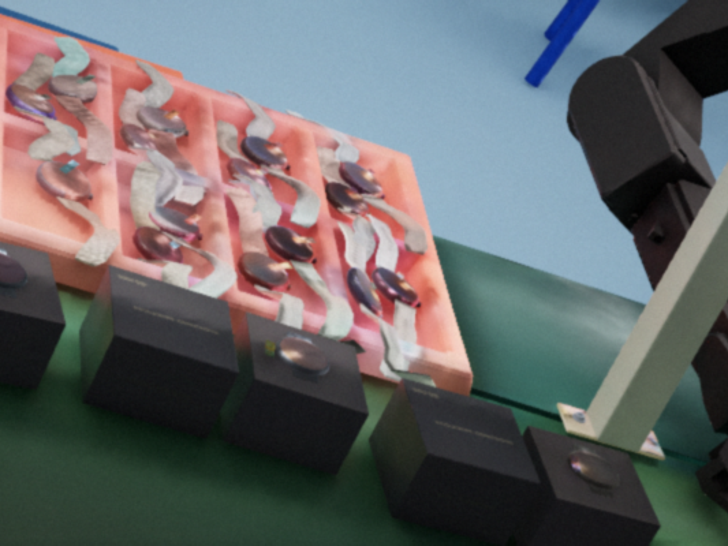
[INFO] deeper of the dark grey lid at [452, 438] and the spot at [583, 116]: the spot at [583, 116]
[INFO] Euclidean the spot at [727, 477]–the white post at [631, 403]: 0.1 m
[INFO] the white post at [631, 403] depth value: 1.8 m
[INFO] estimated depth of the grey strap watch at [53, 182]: 1.7 m
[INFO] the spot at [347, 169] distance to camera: 2.0 m
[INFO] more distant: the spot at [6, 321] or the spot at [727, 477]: the spot at [727, 477]
